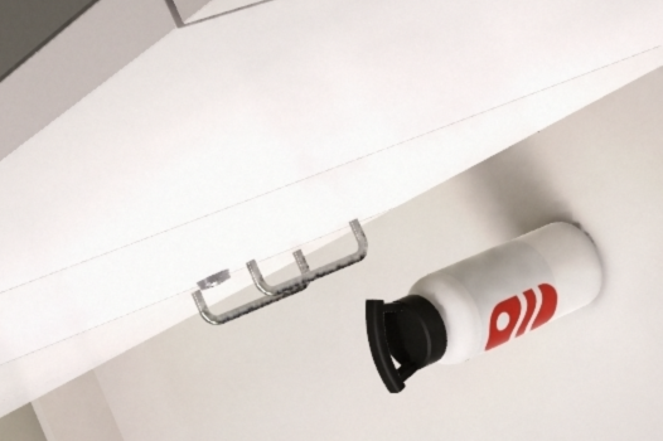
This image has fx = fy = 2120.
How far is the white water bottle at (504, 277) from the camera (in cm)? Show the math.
Actual span: about 9.0 cm
Opposite edges: (491, 248), (528, 331)
Apparent span = sqrt((528 - 491)^2 + (331 - 248)^2) = 91 px
Distance from the camera = focal length * actual span / apparent span = 2120 * 9.0 / 91 = 209.7 cm
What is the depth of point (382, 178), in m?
1.299
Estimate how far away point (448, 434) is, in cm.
240.9
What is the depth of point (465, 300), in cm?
203.5
